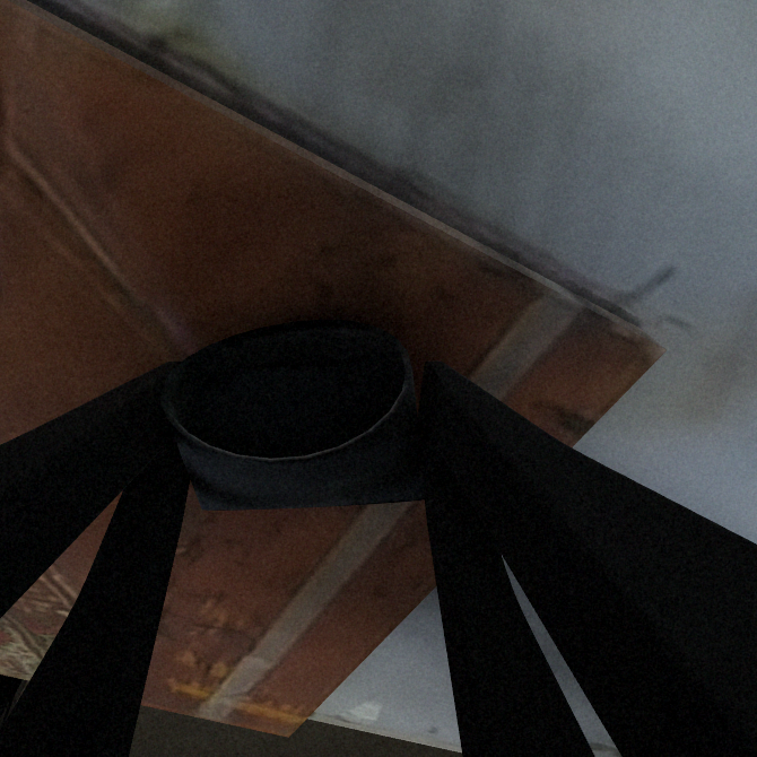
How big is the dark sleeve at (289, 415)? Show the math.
True size ≈ 3.3 cm
Endpoints: (169, 423), (415, 407)
Size in the image = √((415 - 169)² + (423 - 407)²) = 247 px
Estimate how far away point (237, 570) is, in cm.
12.8
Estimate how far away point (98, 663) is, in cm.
5.8
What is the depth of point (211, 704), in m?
0.162
